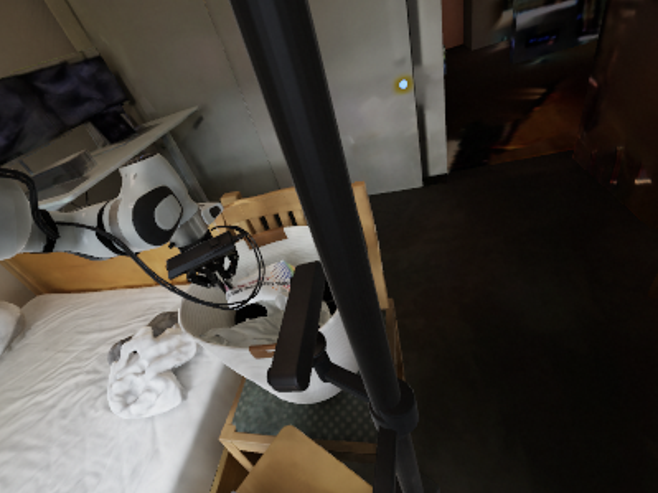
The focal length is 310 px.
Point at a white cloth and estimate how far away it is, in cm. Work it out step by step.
Location: (144, 396)
Opposite edges: (135, 418), (162, 333)
Span in pixels = √((162 − 135)² + (418 − 333)²) = 89 px
Real span ≈ 27.9 cm
Depth = focal length × real span ÷ span in pixels = 310 × 27.9 ÷ 89 = 97.2 cm
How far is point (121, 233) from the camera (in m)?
0.488
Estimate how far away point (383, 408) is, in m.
0.328
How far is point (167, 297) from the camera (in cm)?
138.6
